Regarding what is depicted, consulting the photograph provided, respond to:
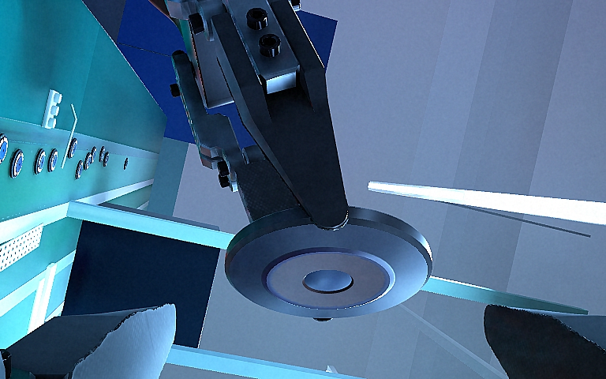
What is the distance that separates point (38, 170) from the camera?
117.1 cm

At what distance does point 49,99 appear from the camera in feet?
3.76

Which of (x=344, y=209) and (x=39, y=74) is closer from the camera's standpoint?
(x=344, y=209)

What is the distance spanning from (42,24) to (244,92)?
1003mm

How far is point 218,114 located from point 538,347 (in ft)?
0.47

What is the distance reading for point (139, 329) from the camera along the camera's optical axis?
10.3 centimetres

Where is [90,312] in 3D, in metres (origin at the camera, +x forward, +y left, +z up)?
(1.841, 0.638, -0.368)

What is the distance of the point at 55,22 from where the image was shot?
1087 mm

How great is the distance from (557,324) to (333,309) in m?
0.08

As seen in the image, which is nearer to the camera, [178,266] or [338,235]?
[338,235]

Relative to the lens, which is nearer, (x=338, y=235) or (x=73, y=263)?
(x=338, y=235)

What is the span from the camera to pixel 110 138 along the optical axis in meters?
2.01

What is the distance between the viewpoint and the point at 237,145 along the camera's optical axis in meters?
0.21

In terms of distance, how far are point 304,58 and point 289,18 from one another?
0.01 m

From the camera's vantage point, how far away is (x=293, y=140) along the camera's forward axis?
136 millimetres

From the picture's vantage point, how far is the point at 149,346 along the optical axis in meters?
0.11

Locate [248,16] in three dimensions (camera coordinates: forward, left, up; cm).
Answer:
(14.6, 1.3, 4.1)
